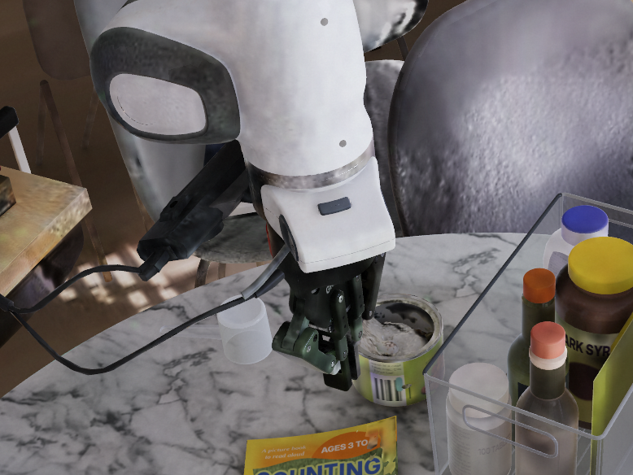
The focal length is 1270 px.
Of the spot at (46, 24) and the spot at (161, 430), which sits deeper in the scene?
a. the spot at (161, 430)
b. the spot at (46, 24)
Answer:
b.
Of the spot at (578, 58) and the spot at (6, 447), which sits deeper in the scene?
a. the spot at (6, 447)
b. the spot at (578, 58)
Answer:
b.
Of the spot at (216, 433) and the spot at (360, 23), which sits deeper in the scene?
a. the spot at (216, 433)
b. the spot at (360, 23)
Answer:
b.
